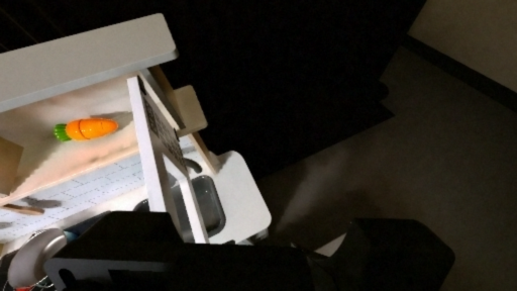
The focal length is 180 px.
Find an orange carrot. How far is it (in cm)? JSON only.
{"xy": [91, 130], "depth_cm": 30.6}
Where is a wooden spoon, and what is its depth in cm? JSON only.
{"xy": [27, 212], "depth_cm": 42.3}
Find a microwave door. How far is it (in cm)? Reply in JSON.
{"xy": [151, 133], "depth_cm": 18.4}
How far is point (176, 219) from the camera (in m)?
0.153
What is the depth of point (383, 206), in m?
1.006
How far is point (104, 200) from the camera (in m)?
0.537
